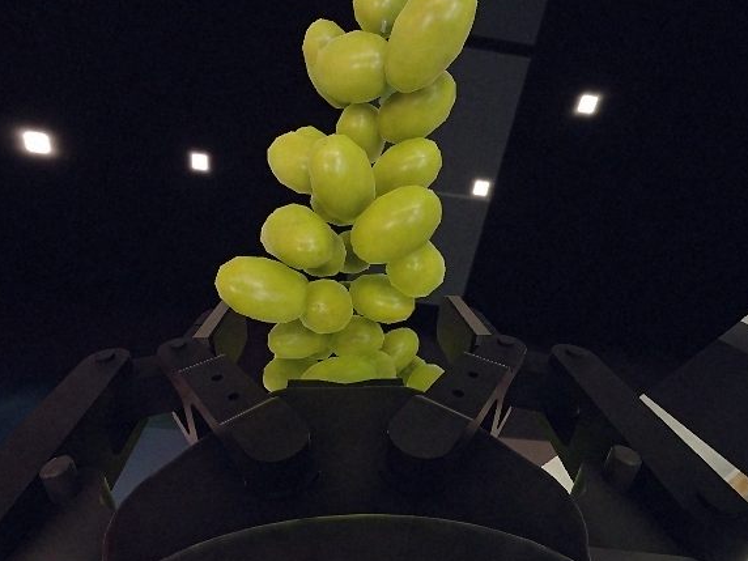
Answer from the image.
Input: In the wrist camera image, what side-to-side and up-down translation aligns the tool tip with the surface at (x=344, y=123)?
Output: Right: 0.1 centimeters and up: 7.6 centimeters.
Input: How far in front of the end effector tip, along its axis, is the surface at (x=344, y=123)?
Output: Roughly 0.5 centimeters.
